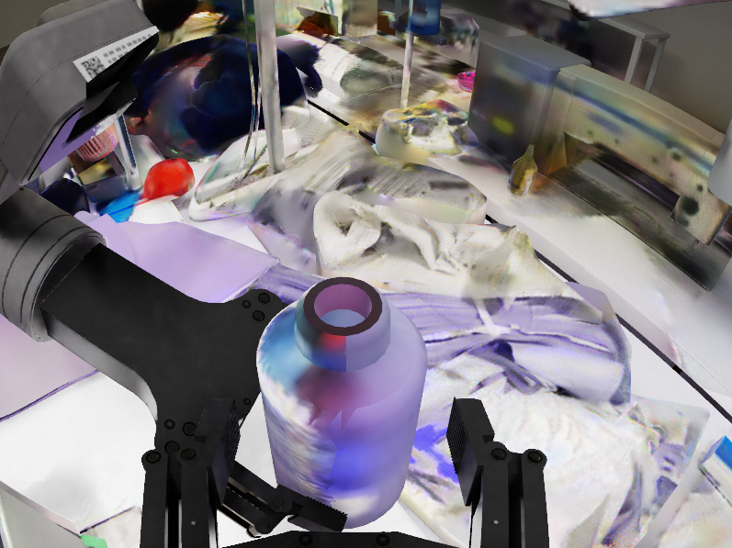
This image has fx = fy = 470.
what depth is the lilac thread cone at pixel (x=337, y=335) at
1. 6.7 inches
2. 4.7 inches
2
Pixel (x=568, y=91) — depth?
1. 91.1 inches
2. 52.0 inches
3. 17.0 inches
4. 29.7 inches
4
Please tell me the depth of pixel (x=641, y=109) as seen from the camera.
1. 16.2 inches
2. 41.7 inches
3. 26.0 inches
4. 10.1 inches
3
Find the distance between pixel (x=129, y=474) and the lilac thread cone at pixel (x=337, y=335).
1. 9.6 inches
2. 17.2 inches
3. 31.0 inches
2
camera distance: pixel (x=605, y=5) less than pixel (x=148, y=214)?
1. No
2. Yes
2
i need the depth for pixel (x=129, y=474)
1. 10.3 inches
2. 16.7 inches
2
